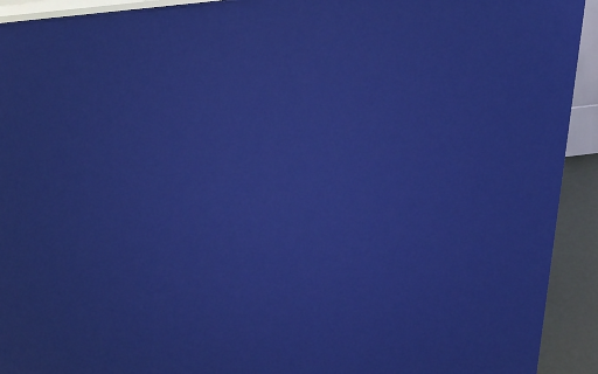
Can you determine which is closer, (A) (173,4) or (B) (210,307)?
(A) (173,4)

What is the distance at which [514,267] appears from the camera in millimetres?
1360

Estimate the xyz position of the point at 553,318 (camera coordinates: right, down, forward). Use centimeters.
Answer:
(20.3, 10.5, 163.4)

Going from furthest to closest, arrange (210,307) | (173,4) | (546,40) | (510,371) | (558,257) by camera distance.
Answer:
(558,257) > (510,371) > (210,307) > (546,40) > (173,4)

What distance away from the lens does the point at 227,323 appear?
134.1 centimetres

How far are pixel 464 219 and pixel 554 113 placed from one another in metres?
0.096

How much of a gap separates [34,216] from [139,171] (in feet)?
0.233

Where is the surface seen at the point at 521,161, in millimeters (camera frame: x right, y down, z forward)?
(142, -16, 1300)

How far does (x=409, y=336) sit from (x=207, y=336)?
14.1cm

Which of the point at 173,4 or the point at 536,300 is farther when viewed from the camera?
the point at 536,300

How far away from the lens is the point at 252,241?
1.298 meters

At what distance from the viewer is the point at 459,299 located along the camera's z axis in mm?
1370

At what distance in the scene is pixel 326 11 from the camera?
1.192 meters

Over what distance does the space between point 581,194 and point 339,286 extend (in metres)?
0.466

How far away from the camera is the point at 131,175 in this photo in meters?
1.243

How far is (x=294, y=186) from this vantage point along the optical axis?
127.5 cm

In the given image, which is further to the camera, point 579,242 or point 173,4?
point 579,242

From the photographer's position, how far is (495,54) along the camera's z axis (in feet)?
4.062

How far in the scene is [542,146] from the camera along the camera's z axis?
1.295m

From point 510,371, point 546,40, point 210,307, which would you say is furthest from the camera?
point 510,371

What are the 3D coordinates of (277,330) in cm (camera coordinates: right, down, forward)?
(-1.4, 9.5, 135.5)

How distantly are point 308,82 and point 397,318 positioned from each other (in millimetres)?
219

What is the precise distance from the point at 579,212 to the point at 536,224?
1.318 feet
